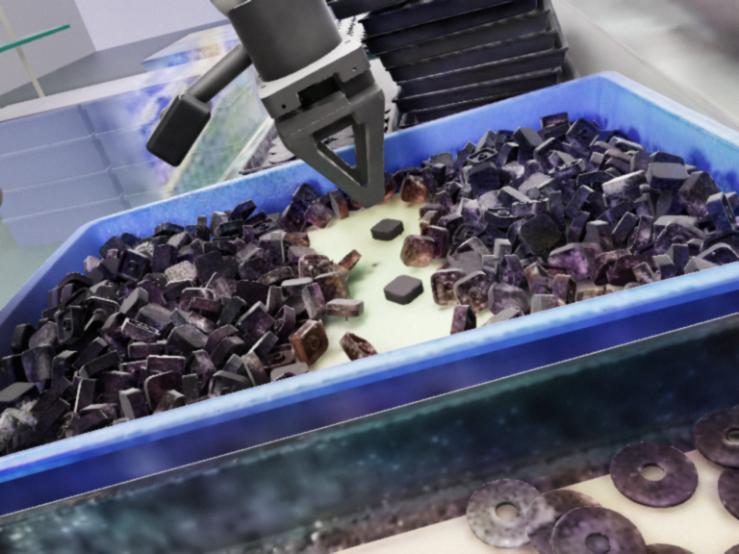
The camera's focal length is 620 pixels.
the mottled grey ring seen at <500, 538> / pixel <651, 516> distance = 53 millimetres
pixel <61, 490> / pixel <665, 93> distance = 568 millimetres
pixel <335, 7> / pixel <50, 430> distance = 353 millimetres
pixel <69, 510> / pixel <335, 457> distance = 101 millimetres
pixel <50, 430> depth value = 332 millimetres
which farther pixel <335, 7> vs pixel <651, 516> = pixel <335, 7>
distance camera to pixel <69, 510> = 231 millimetres
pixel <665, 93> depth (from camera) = 570 millimetres
